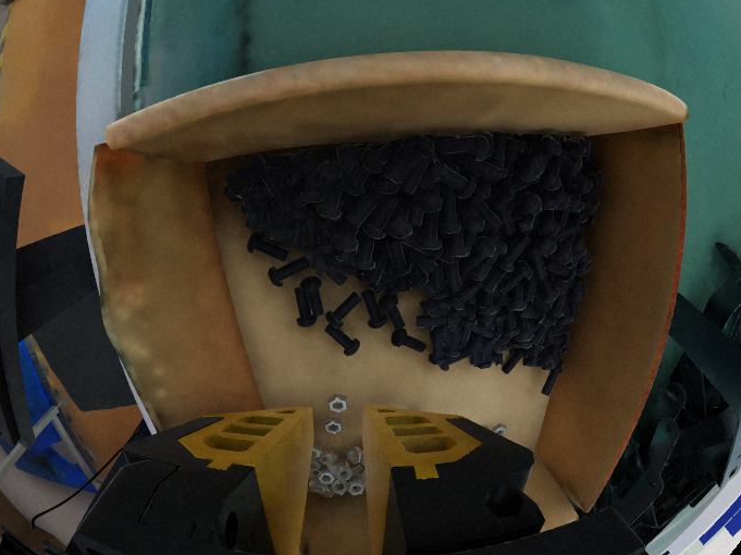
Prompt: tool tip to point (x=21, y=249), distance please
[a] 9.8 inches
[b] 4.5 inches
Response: [a] 9.8 inches

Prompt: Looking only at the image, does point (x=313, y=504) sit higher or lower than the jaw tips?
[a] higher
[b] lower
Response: [b] lower

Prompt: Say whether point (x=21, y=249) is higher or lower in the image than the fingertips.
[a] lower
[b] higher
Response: [b] higher

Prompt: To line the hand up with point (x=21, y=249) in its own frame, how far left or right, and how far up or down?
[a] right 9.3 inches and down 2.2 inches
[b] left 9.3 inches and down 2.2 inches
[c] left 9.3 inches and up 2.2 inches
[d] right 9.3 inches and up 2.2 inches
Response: [c] left 9.3 inches and up 2.2 inches

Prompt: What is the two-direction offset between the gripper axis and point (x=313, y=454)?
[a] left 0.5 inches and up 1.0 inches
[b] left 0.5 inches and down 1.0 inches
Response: [b] left 0.5 inches and down 1.0 inches

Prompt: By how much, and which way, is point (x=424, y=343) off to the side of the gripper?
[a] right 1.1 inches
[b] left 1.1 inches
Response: [a] right 1.1 inches

